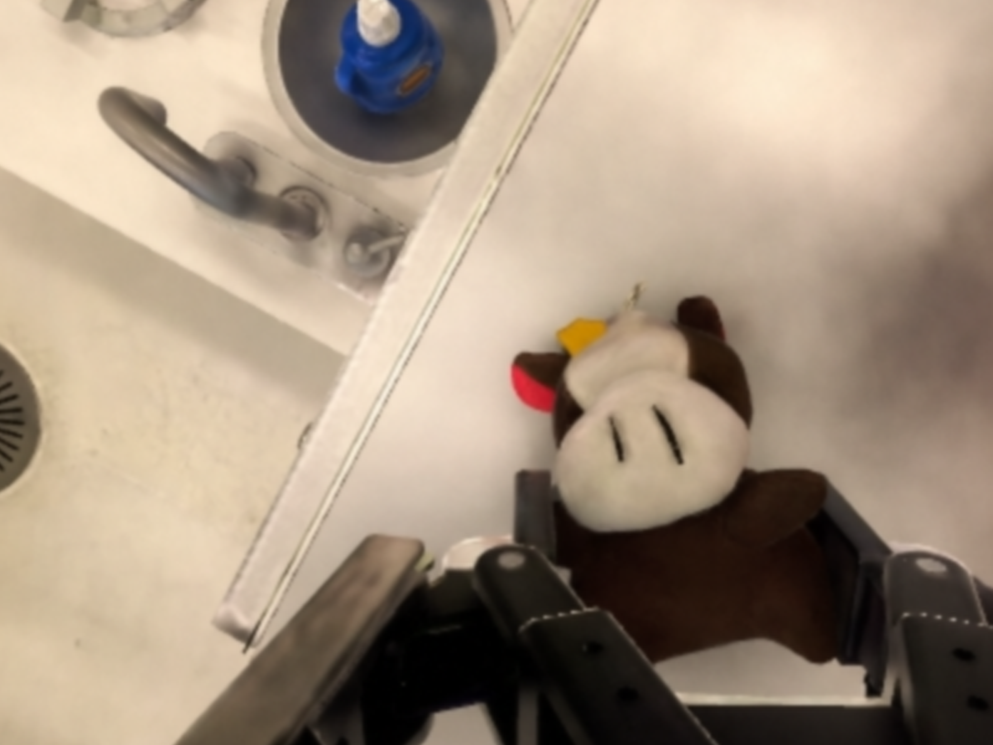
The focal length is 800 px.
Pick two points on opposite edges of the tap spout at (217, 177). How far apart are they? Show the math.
Actual size ≈ 13.6 cm
Opposite edges: (101, 94), (297, 235)
Size in the image = √((297 - 101)² + (235 - 94)²) = 241 px
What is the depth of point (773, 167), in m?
0.163
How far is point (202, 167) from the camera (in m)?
0.384
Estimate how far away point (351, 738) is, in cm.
10.0
